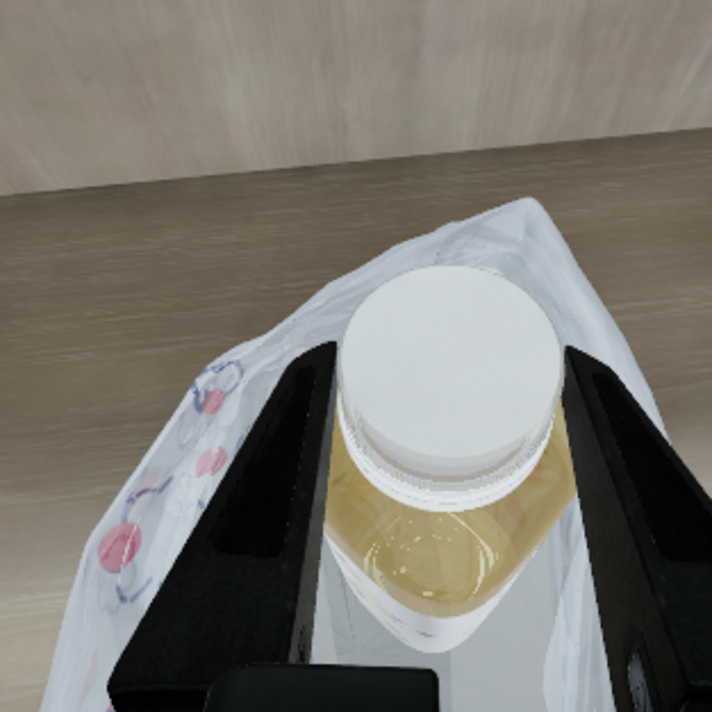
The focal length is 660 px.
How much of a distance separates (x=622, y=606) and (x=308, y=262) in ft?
0.962

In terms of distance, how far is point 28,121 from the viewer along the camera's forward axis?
34.7 cm

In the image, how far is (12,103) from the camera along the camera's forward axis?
33.7cm

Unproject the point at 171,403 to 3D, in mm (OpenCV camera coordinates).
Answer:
(-88, 23, 325)

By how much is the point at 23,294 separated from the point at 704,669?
1.201 feet

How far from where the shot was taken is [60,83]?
0.329 m

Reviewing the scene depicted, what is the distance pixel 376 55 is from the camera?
32.8 cm

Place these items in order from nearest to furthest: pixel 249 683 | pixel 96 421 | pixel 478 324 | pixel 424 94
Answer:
1. pixel 249 683
2. pixel 478 324
3. pixel 96 421
4. pixel 424 94

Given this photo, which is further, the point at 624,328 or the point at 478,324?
the point at 624,328

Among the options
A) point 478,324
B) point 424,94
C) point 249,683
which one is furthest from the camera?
point 424,94

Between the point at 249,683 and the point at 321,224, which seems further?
the point at 321,224

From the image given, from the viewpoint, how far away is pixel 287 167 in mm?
389

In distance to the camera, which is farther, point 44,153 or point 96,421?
point 44,153

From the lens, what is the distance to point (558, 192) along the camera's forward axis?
37.2 cm

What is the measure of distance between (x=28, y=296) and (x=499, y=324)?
0.313 meters

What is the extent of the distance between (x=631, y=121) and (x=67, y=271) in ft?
1.067

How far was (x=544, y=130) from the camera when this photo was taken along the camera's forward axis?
1.248 ft

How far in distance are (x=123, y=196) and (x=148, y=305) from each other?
7.6 cm

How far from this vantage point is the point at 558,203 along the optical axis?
0.369m

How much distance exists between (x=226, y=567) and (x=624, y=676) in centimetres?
5.2

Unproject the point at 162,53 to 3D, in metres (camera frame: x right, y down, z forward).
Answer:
(-0.088, -0.139, 0.319)

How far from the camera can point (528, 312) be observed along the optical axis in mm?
115

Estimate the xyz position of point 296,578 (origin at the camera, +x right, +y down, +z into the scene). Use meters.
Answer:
(-0.007, 0.026, 0.076)
